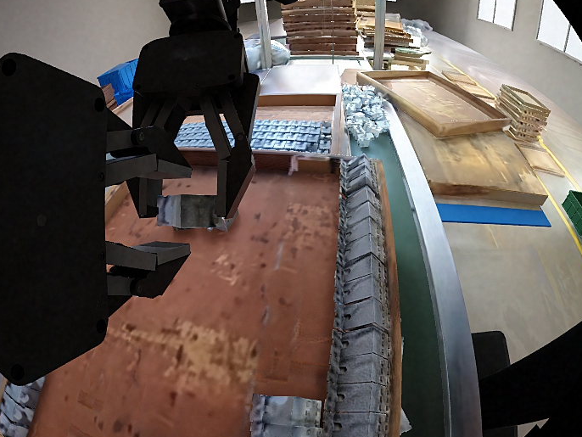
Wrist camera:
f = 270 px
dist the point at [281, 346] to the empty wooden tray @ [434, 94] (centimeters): 107.7
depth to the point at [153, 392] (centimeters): 19.3
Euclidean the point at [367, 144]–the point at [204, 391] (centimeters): 61.0
